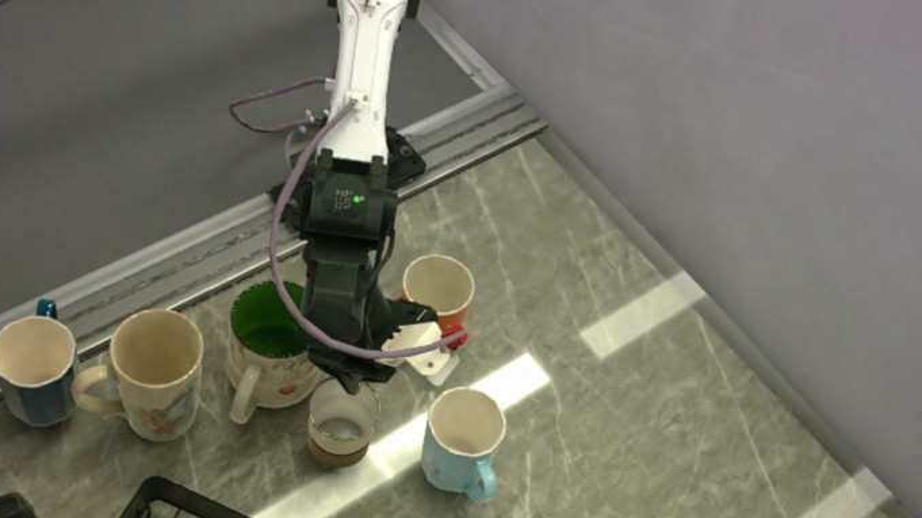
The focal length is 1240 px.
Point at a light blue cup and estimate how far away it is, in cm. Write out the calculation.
Position in the image: (470, 445)
Opposite edges: (456, 492), (471, 388)
Span in pixels = sqrt((471 - 456)^2 + (492 - 388)^2) = 105 px
Real span ≈ 12.0 cm
Depth = focal length * real span / span in pixels = 1240 * 12.0 / 105 = 141.7 cm
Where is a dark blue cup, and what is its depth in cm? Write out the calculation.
Position in the image: (29, 363)
Opposite edges: (16, 321), (64, 419)
Span in pixels = sqrt((64 - 16)^2 + (419 - 321)^2) = 109 px
Real span ≈ 11.8 cm
Depth = focal length * real span / span in pixels = 1240 * 11.8 / 109 = 134.2 cm
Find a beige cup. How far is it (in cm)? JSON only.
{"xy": [146, 356], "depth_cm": 134.0}
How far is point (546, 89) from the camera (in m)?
1.68
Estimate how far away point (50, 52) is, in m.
1.64
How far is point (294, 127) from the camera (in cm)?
163.2
